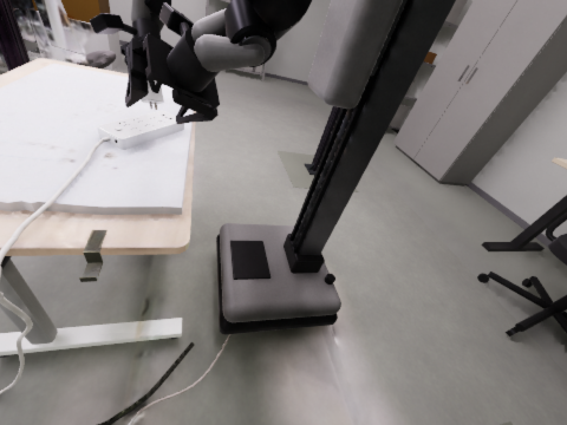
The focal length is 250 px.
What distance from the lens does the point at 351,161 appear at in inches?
29.85

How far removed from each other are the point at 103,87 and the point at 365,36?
2.785 ft

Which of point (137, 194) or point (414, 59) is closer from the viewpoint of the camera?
point (137, 194)

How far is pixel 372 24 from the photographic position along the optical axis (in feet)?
1.65

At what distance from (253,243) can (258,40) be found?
0.89 m

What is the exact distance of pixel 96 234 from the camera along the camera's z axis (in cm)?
41.2

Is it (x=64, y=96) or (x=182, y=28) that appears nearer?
(x=182, y=28)

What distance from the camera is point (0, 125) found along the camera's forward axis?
53.6cm

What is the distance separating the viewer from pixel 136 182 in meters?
0.51

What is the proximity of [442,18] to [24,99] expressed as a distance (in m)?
1.05

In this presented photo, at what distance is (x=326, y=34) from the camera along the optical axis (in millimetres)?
597

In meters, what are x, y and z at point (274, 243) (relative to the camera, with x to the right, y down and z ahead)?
(-0.043, 0.146, 1.146)

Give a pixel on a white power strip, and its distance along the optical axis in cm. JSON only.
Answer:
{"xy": [131, 135], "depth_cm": 59.1}

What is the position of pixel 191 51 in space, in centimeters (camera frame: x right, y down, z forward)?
(-10.9, -19.1, 29.3)

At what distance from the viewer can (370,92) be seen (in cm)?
63.9

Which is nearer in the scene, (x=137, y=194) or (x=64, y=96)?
(x=137, y=194)

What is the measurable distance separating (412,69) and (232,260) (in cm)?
84.6

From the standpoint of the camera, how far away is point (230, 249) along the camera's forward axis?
3.436 feet
